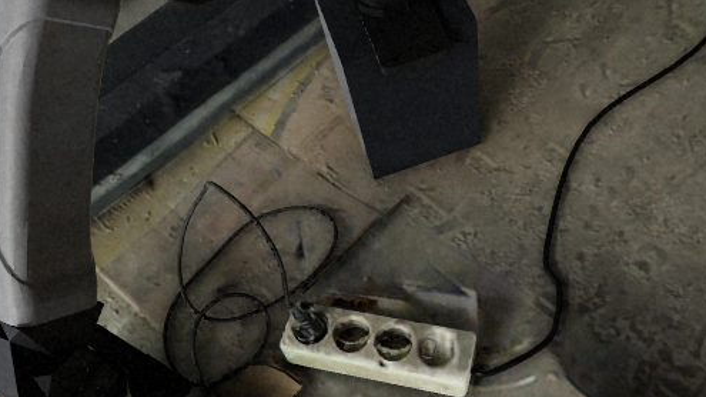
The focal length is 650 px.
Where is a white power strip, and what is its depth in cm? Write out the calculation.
Location: (362, 350)
Edge pixels: (285, 328), (473, 365)
Apparent size = √((473 - 285)² + (365 - 328)²) = 192 px
Real size ≈ 20.1 cm
Distance = focal length × real size / apparent size = 650 × 20.1 / 192 = 68.0 cm
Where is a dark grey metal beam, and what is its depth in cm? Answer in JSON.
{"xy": [177, 134], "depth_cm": 81.4}
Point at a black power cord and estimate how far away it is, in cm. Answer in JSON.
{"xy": [287, 300], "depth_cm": 63.9}
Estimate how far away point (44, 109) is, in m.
0.326
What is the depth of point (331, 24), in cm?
66.2
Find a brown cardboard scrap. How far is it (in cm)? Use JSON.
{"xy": [274, 389], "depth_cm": 68.9}
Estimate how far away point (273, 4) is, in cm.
83.2
